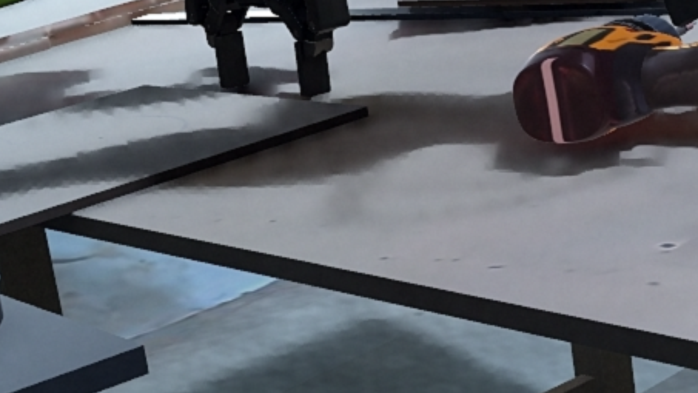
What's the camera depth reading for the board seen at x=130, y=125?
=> Approx. 1248 millimeters.
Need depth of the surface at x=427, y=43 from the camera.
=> Approx. 1417 millimeters.
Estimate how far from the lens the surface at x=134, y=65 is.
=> Approx. 1520 millimeters.
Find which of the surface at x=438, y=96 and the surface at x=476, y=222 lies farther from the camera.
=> The surface at x=438, y=96.
